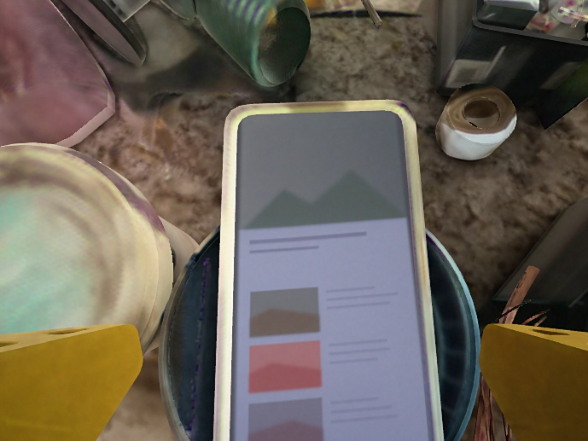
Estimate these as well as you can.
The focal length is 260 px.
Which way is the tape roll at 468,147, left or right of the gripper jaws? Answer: right
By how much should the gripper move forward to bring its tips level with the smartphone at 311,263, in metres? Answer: 0.032 m
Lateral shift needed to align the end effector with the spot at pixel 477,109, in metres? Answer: right: 0.127 m
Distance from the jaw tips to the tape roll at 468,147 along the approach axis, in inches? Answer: 5.8 in
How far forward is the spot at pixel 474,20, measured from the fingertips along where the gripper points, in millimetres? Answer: 142 mm
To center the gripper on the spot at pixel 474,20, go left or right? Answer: right
